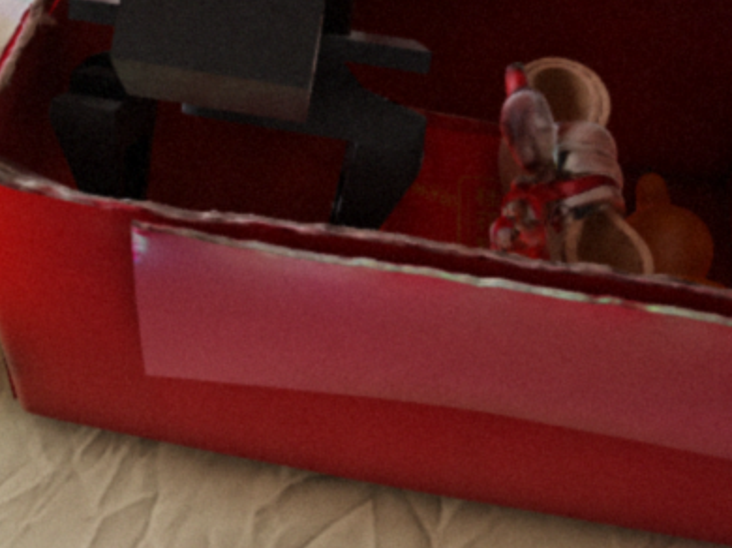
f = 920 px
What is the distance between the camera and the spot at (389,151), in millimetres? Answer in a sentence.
In camera coordinates, the spot at (389,151) has a depth of 268 millimetres.
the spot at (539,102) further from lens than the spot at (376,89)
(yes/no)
No.
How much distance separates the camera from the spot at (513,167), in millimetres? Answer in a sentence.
From the viewpoint of this photo, the spot at (513,167) is 347 millimetres away.
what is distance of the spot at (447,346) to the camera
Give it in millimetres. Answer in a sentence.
The distance from the camera to the spot at (447,346) is 247 millimetres.
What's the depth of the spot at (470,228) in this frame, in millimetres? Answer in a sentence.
The z-distance from the camera to the spot at (470,228) is 344 millimetres.
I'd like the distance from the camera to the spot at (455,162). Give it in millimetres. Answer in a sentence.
The distance from the camera to the spot at (455,162) is 365 millimetres.
